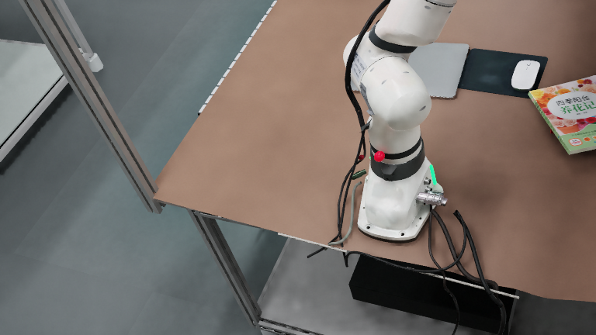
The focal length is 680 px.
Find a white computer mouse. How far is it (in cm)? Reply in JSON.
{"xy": [523, 70], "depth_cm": 175.4}
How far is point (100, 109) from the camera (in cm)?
154.9
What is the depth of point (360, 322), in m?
2.108
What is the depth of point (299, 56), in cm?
203.9
